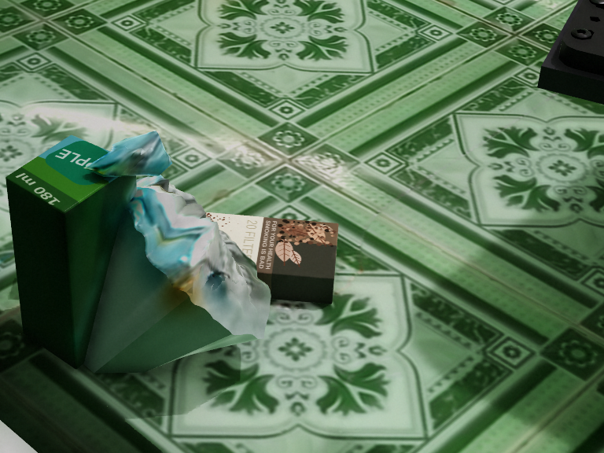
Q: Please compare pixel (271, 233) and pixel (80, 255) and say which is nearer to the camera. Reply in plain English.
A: Of pixel (271, 233) and pixel (80, 255), the lower depth value goes to pixel (80, 255).
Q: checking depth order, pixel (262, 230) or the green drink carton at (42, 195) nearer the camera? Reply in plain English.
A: Between pixel (262, 230) and the green drink carton at (42, 195), the one closer to the camera is the green drink carton at (42, 195).
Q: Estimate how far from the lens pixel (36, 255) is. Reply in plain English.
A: Relative to the camera, pixel (36, 255) sits at a depth of 74.1 centimetres.
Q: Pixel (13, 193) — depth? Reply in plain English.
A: Pixel (13, 193) is at a depth of 72.6 centimetres.
